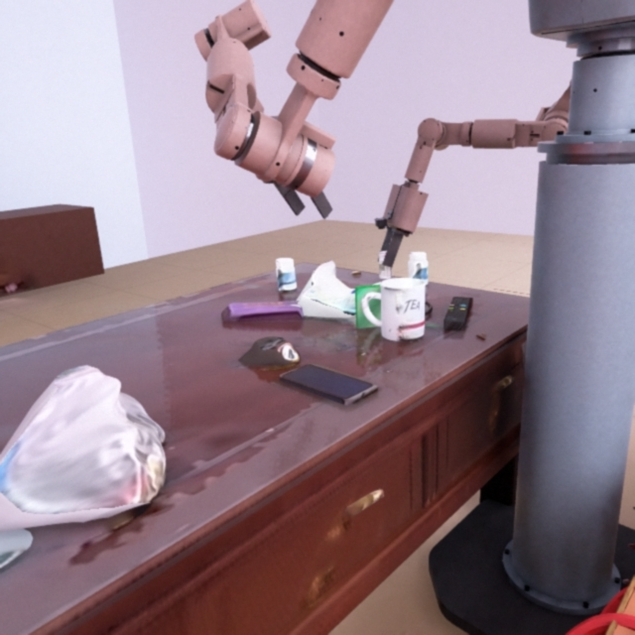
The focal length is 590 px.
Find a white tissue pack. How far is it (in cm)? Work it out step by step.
Pixel: (324, 300)
Opposite edges: (326, 261), (326, 317)
Apparent size = 317 - 261 = 56 px
True size: about 12.0 cm
Distance = focal length * true size / apparent size = 590 * 12.0 / 56 = 126.4 cm
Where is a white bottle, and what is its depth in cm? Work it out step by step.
Pixel: (282, 269)
Opposite edges: (283, 258), (288, 291)
Apparent size = sqrt((288 - 283)^2 + (291 - 258)^2) = 33 px
True size: about 8.2 cm
Distance = focal length * true size / apparent size = 590 * 8.2 / 33 = 146.6 cm
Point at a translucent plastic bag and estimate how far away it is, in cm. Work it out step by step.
Pixel: (92, 432)
Opposite edges: (68, 370), (87, 520)
Apparent size = sqrt((87 - 68)^2 + (520 - 370)^2) = 151 px
True size: about 16.6 cm
Distance = focal length * true size / apparent size = 590 * 16.6 / 151 = 64.9 cm
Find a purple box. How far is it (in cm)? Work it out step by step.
Pixel: (281, 309)
Opposite edges: (224, 310), (302, 310)
Apparent size = 302 - 224 = 78 px
True size: about 16.7 cm
Distance = focal length * true size / apparent size = 590 * 16.7 / 78 = 126.3 cm
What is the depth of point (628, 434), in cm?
97.1
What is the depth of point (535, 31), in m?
0.816
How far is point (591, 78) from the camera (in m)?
0.830
